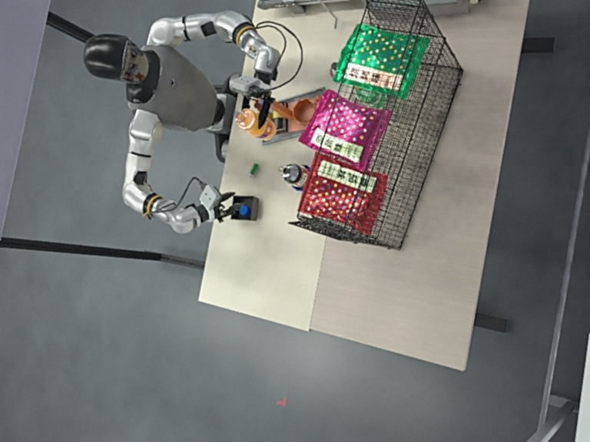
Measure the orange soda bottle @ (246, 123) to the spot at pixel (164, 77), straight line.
They're about 0.30m apart.
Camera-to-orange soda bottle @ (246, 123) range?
The camera is 1.40m from the orange soda bottle @ (246, 123).
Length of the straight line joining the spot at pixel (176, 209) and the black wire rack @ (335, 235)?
Roughly 0.52m in a straight line.
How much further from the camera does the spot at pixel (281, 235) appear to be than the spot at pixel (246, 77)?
0.23m, approximately.
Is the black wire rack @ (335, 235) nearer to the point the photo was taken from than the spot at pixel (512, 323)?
Yep
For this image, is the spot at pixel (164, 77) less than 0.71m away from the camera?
Nope
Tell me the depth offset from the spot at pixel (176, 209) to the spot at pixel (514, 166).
Around 0.57m deeper.
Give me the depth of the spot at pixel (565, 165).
The camera is 1.97m from the spot at pixel (565, 165).
